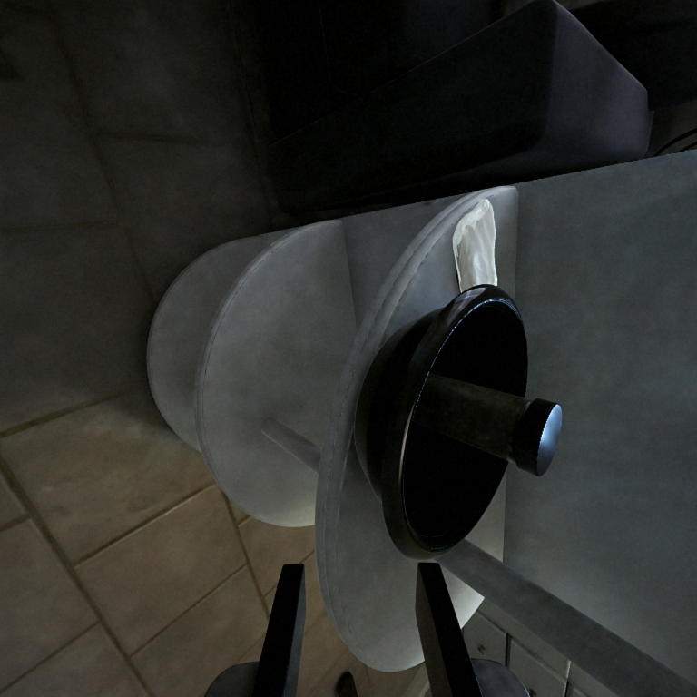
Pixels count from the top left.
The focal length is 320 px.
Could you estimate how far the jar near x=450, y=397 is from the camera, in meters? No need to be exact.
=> 0.21
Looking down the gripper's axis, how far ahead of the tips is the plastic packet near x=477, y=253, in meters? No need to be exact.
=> 0.18
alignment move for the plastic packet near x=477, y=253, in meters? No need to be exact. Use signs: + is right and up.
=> 0.10, 0.12
